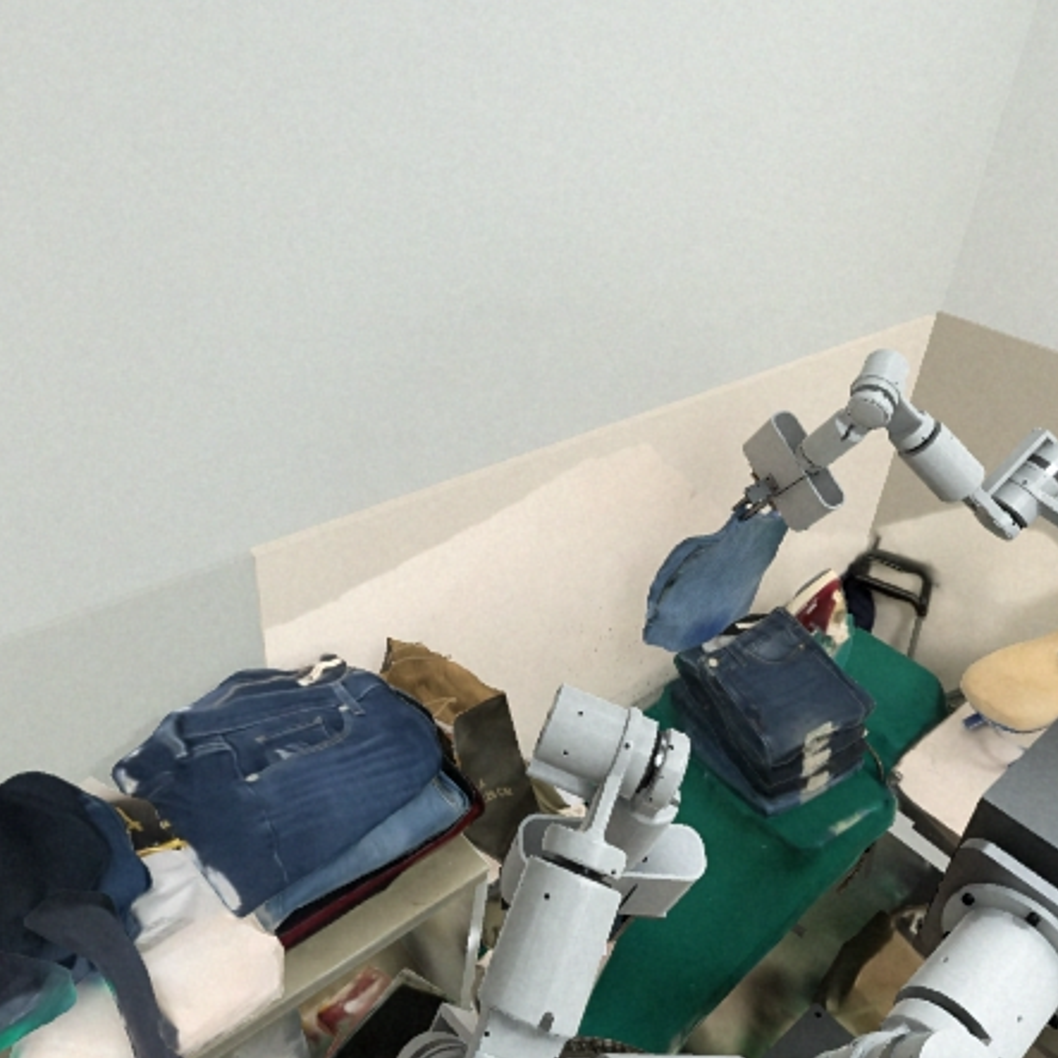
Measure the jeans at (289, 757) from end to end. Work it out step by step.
Actual size ≈ 27.5 cm
Opposite edges: (179, 842), (387, 683)
Apparent size = √((387 - 179)² + (842 - 683)²) = 262 px
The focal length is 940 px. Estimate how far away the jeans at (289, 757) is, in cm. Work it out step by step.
Depth = focal length · actual size / apparent size = 940 · 27.5 / 262 = 98.7 cm
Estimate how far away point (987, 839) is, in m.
0.873
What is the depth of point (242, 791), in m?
0.969
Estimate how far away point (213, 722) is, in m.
1.040
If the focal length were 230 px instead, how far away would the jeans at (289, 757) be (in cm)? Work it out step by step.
Depth = focal length · actual size / apparent size = 230 · 27.5 / 262 = 24.1 cm
